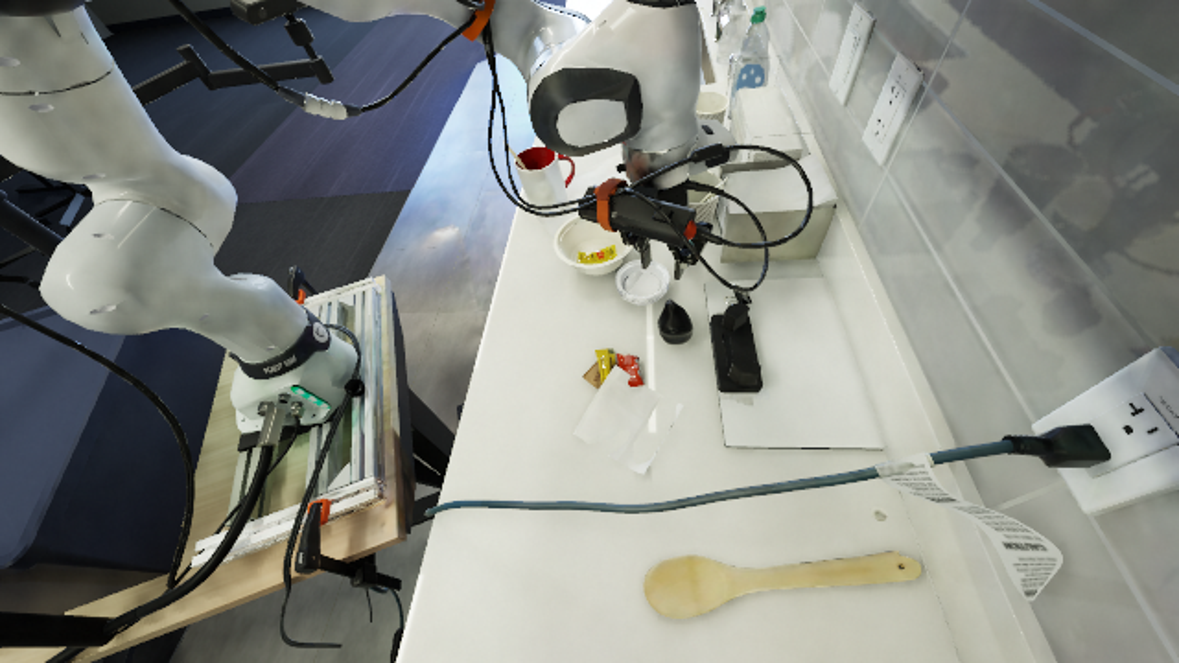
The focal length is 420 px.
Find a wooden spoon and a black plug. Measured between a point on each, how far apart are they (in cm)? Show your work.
Wooden spoon: at (689, 575), depth ≈ 48.8 cm
Black plug: at (1067, 452), depth ≈ 28.8 cm
Offset across the image ≈ 29.0 cm
Depth offset = 48.8 - 28.8 = 20.0 cm
Distance = √(offset across the image² + depth offset²) = √(29.0² + 20.0²) = 35.2 cm
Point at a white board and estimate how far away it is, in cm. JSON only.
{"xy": [815, 372], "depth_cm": 61.3}
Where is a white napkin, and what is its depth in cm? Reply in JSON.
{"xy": [625, 415], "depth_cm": 61.5}
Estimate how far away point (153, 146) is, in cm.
42.8
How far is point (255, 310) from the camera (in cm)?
57.7
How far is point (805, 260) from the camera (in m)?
0.75
